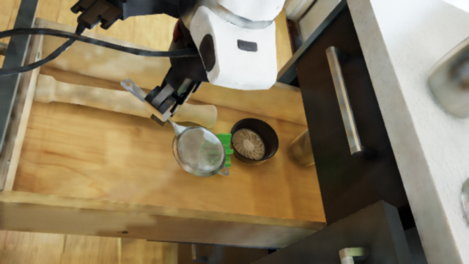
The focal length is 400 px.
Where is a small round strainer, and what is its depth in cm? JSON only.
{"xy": [207, 163], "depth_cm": 51.8}
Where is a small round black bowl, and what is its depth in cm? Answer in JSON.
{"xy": [257, 128], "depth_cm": 73.8}
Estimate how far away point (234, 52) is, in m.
0.34
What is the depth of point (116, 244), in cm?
112.3
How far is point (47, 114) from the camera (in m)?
0.58
